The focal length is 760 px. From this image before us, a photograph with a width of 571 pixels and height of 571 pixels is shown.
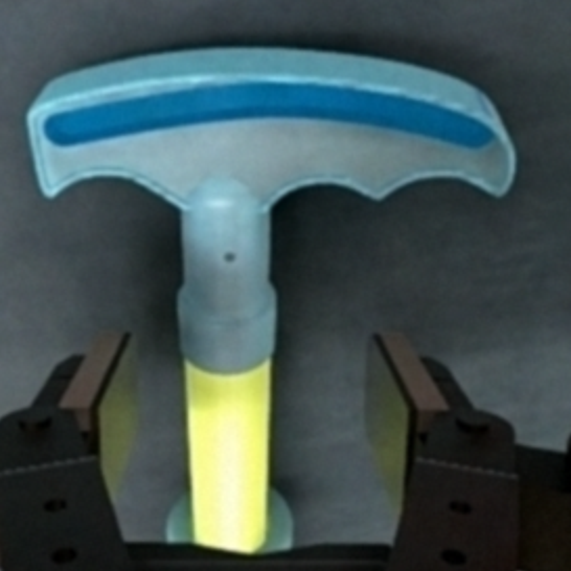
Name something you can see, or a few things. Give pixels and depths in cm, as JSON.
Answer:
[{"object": "long yellow-green toy", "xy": [216, 170], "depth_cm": 12.2}]

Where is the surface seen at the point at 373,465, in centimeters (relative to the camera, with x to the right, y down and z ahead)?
(2.2, 4.6, 20.0)

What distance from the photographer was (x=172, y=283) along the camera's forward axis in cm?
16.1

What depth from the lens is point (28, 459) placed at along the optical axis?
0.335ft

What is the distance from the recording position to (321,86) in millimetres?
118

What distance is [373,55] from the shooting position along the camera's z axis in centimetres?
13.2

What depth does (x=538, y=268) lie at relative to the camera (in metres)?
0.163

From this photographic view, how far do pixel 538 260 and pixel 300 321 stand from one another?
0.170 feet

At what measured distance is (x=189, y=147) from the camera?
0.120 m

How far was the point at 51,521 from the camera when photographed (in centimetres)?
8.1

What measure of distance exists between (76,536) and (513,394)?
0.131 m

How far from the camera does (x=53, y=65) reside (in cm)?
13.0

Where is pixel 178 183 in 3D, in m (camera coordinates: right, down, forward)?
(-0.018, -0.017, 0.124)
